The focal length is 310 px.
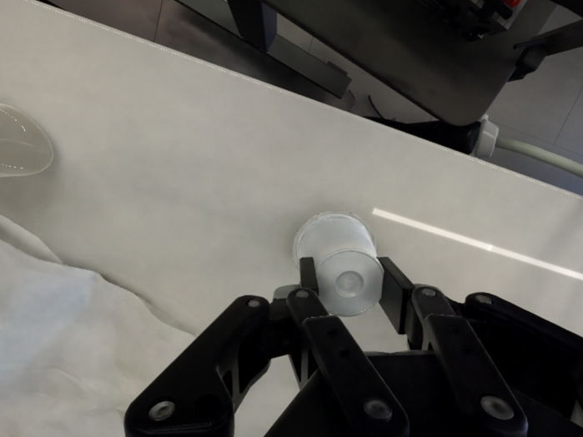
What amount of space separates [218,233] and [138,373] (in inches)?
4.82

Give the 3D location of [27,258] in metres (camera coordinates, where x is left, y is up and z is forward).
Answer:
(0.162, -0.025, 0.193)

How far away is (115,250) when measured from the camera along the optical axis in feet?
0.715

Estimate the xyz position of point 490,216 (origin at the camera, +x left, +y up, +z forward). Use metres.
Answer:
(-0.144, 0.002, 0.224)

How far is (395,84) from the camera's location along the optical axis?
236mm

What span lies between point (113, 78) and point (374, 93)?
961 mm

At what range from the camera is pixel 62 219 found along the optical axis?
210mm

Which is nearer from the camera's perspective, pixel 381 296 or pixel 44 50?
pixel 381 296

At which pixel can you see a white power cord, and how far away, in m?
(505, 143), 0.234 m

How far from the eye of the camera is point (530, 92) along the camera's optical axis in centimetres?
103.1

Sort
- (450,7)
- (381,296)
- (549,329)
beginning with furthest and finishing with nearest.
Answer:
1. (450,7)
2. (381,296)
3. (549,329)

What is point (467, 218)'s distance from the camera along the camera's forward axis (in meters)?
0.224

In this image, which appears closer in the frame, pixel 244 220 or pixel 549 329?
pixel 549 329

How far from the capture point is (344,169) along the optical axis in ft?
0.689

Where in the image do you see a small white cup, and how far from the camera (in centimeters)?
(344, 237), 16.3 centimeters

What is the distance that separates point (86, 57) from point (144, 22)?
0.942 metres

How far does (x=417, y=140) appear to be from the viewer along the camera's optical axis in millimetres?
207

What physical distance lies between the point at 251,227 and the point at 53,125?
5.43 inches

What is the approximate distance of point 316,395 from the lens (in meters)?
0.077
